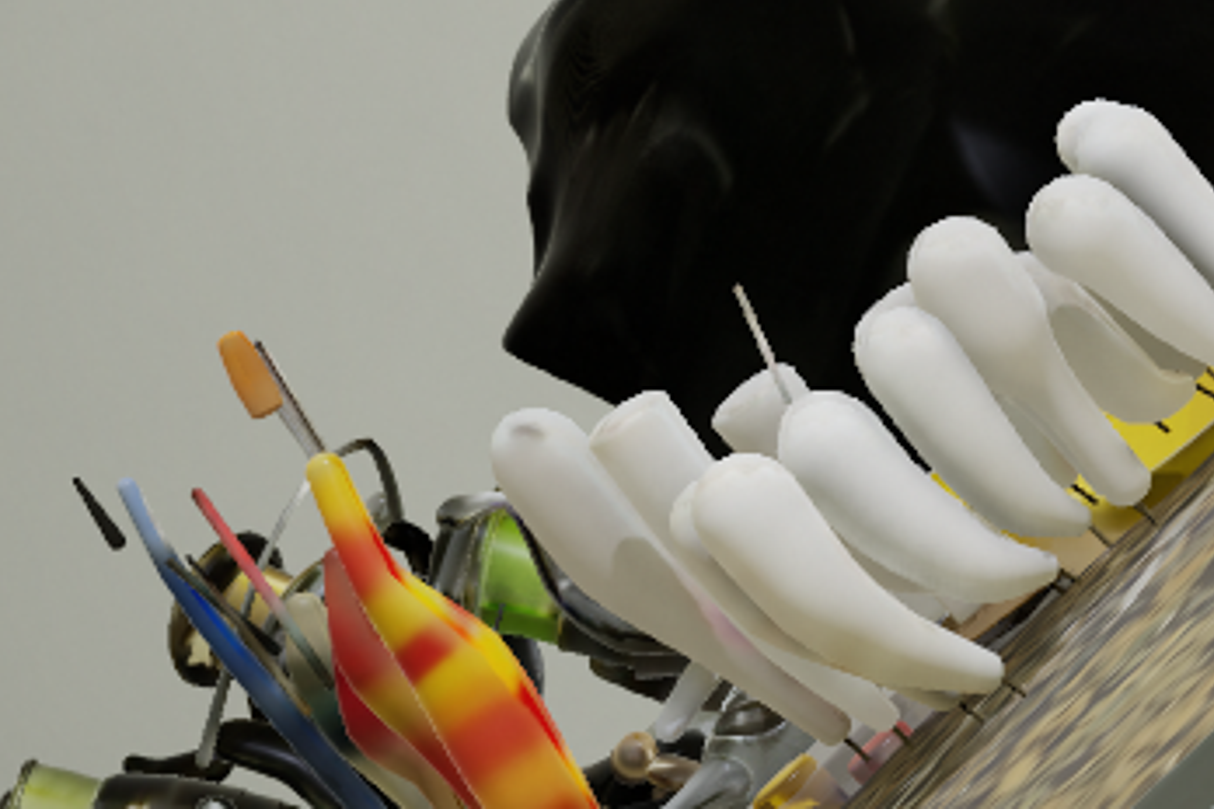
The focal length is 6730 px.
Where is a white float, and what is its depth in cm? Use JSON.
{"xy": [922, 524], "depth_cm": 120.2}
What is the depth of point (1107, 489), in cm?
122.7
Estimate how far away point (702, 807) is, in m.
1.591
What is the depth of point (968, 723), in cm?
123.7
